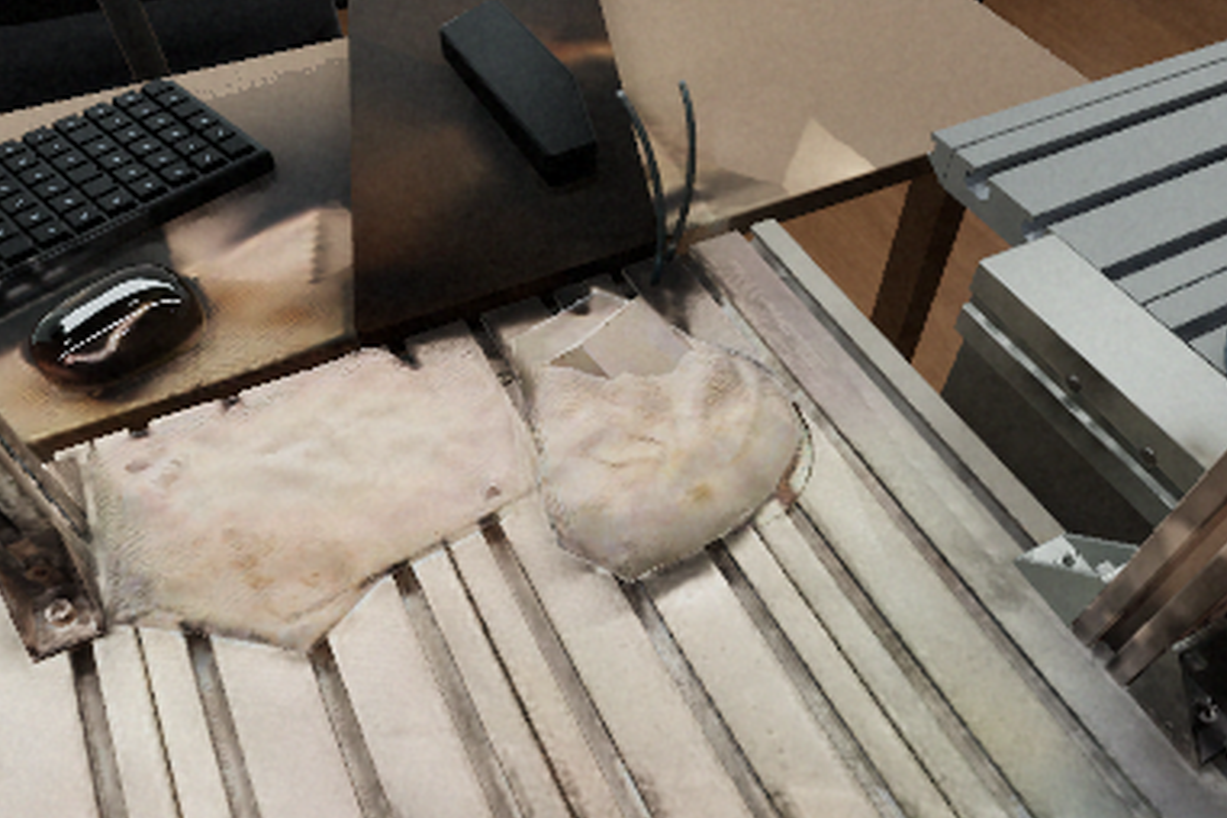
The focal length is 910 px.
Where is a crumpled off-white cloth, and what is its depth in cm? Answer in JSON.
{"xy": [677, 475], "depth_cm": 37.7}
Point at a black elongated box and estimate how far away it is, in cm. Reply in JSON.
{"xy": [552, 143], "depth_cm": 50.1}
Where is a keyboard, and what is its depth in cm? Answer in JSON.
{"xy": [146, 181], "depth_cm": 50.3}
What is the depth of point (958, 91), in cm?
61.7
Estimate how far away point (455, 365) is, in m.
0.433
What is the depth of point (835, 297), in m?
0.474
